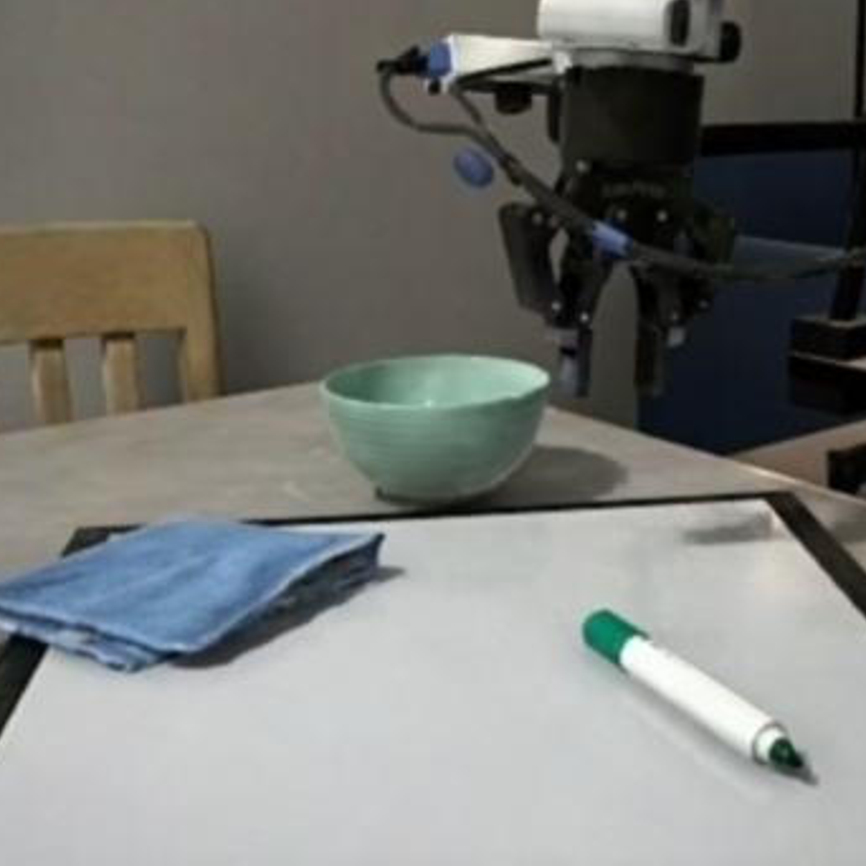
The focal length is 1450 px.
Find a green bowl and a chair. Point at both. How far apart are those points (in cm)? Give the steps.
Green bowl: at (459, 444), depth ≈ 89.7 cm
Chair: at (97, 292), depth ≈ 127.8 cm
Offset across the image ≈ 38.3 cm
Depth offset = 127.8 - 89.7 = 38.1 cm
Total distance = √(offset across the image² + depth offset²) = √(38.3² + 38.1²) = 54.0 cm
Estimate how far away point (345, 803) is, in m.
0.540
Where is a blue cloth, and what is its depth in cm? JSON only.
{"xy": [163, 611], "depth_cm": 68.4}
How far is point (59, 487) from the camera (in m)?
0.979
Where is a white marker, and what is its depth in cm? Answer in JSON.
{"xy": [758, 727], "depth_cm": 56.4}
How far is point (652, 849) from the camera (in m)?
0.510
